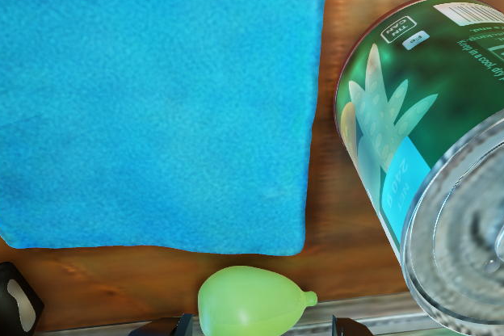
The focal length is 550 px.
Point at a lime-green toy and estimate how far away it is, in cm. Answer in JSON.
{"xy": [241, 291], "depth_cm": 19.8}
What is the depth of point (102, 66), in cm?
16.3
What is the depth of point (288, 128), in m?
0.180
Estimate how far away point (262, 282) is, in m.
0.203
